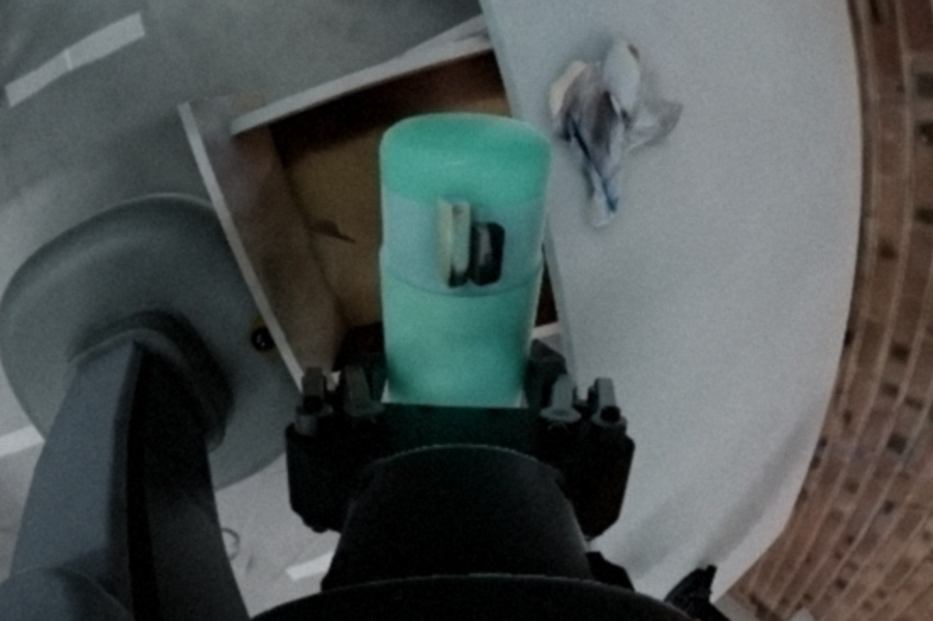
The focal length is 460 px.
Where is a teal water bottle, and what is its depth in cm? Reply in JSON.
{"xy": [481, 288], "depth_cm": 15.5}
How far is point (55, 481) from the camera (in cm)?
27.7
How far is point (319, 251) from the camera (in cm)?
55.7
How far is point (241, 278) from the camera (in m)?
0.672
